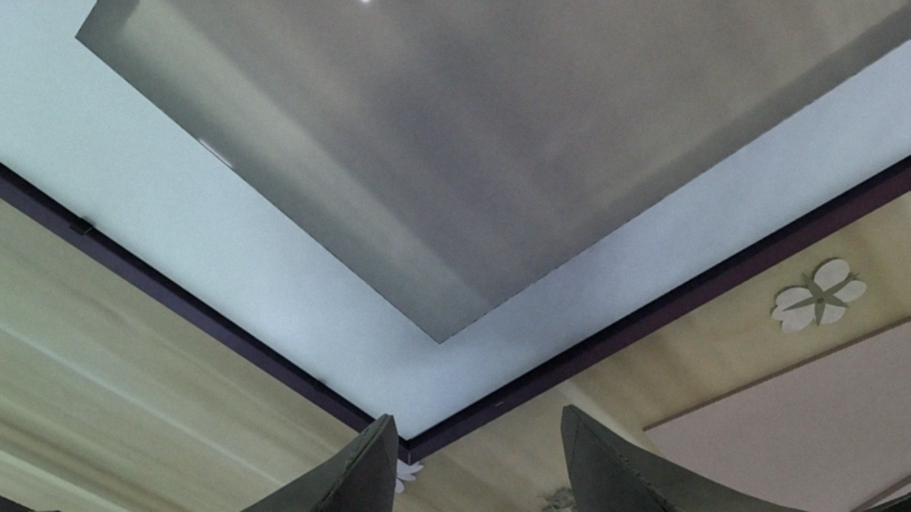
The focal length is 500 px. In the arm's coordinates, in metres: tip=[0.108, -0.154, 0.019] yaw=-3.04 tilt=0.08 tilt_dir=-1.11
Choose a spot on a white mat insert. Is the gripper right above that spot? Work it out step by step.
White mat insert: pixel (165, 209)
Where the gripper would land: (475, 293)
Error right in the image ≈ -0.096 m
Error up in the image ≈ 0.040 m
Image right, in the arm's axes = (cos(yaw), sin(yaw)) = (cos(-3.04), sin(-3.04)) = (-0.995, -0.101)
Image up, in the arm's axes = (-sin(yaw), cos(yaw)) = (0.101, -0.995)
Move = error right × image right + error up × image up = -0.096 × (-0.995, -0.101) + 0.040 × (0.101, -0.995) = (0.100, -0.030) m
Goal = tip + move = (0.108, -0.154) + (0.100, -0.030) = (0.208, -0.184) m
Length of the move = √(0.100² + (-0.030)²) = 0.104 m
Lined up (within 0.02 m)? 0.104 ≥ 0.02, so no
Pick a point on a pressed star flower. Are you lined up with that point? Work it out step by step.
Pressed star flower: pixel (794, 307)
Where the gripper would land: (475, 293)
Error right in the image ≈ 0.125 m
Error up in the image ≈ -0.025 m
Image right, in the arm's axes = (cos(yaw), sin(yaw)) = (cos(-3.04), sin(-3.04)) = (-0.995, -0.101)
Image up, in the arm's axes = (-sin(yaw), cos(yaw)) = (0.101, -0.995)
Move = error right × image right + error up × image up = 0.125 × (-0.995, -0.101) + (-0.025) × (0.101, -0.995) = (-0.127, 0.012) m
Goal = tip + move = (0.108, -0.154) + (-0.127, 0.012) = (-0.019, -0.142) m
Length of the move = √((-0.127)² + 0.012²) = 0.128 m
Lined up (within 0.02 m)? 0.128 ≥ 0.02, so no
